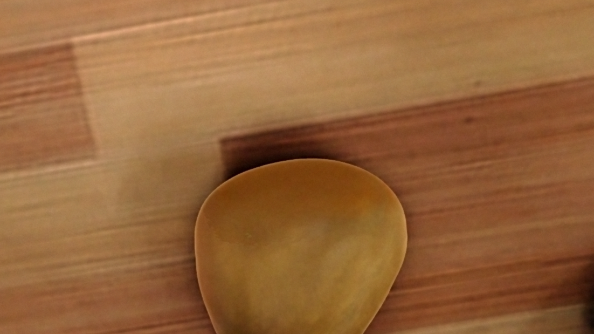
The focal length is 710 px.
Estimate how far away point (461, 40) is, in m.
0.174
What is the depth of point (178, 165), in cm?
18.1
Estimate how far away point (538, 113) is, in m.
0.178
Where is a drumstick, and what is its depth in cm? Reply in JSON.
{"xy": [324, 248], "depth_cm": 14.7}
